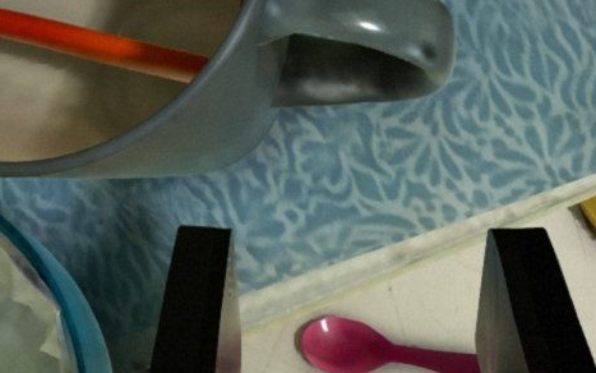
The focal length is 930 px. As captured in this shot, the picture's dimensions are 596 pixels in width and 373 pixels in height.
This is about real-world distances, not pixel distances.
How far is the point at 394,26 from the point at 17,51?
115 mm

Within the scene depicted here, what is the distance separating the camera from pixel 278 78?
230mm

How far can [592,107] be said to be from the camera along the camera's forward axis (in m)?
0.251

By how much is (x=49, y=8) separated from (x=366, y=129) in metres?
0.094

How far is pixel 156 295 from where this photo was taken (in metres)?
0.268

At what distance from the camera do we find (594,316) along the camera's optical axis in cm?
58.8

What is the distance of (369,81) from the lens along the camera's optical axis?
8.59 inches

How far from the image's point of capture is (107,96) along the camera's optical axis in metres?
0.271

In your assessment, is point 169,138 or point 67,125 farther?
point 67,125

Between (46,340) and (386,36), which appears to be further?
(46,340)

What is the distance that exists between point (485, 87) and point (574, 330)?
0.164 metres

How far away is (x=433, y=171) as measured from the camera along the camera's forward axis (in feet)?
0.844

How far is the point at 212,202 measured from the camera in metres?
0.269

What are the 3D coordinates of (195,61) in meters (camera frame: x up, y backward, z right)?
(0.031, -0.234, -0.026)

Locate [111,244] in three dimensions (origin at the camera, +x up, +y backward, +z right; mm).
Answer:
(-17, -273, -55)
